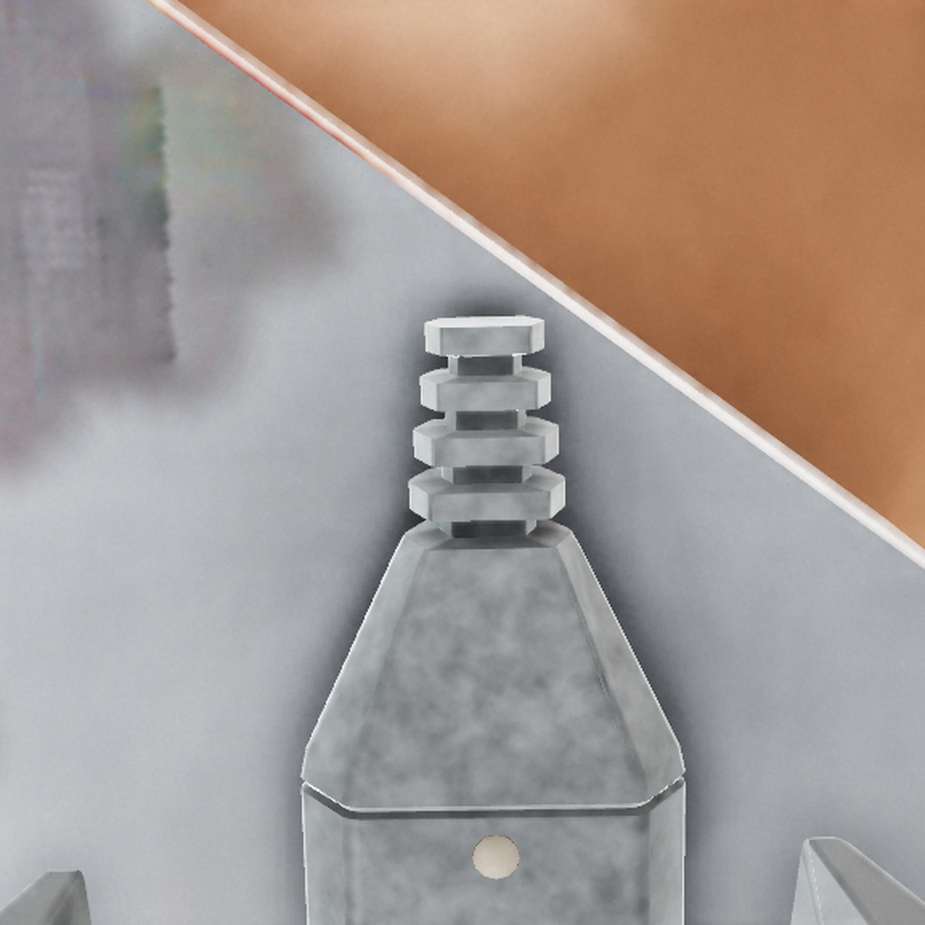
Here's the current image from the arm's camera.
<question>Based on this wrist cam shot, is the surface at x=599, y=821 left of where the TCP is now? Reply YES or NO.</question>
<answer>NO</answer>
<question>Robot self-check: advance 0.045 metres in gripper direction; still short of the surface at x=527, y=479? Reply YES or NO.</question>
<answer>NO</answer>
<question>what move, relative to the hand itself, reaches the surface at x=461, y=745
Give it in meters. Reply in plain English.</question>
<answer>To get to the surface at x=461, y=745: 0.002 metres right, 0.009 metres up and 0.009 metres forward.</answer>
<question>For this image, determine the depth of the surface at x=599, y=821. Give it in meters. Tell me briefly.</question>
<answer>0.117 metres from the camera.</answer>
